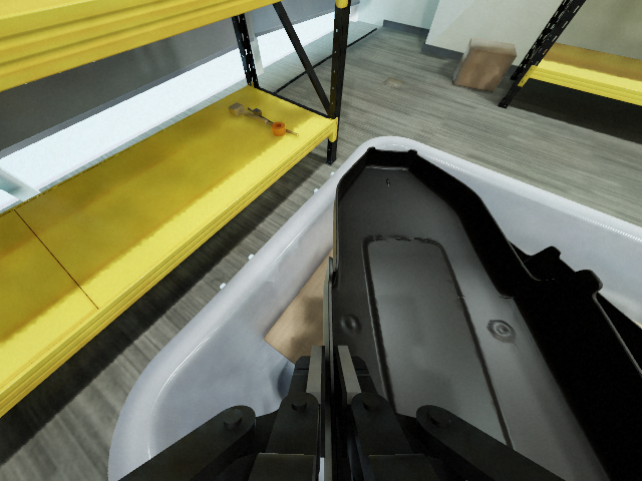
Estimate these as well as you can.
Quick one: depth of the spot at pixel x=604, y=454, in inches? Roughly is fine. Roughly 4 inches
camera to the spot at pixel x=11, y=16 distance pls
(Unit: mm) Roughly 220 millimeters
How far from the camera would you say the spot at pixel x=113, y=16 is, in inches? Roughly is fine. Roughly 11 inches
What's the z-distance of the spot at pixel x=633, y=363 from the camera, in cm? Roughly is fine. Roughly 10 centimeters
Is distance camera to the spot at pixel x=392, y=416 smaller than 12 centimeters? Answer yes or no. Yes
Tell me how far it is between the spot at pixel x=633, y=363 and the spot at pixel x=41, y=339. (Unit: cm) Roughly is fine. Roughly 81 centimeters
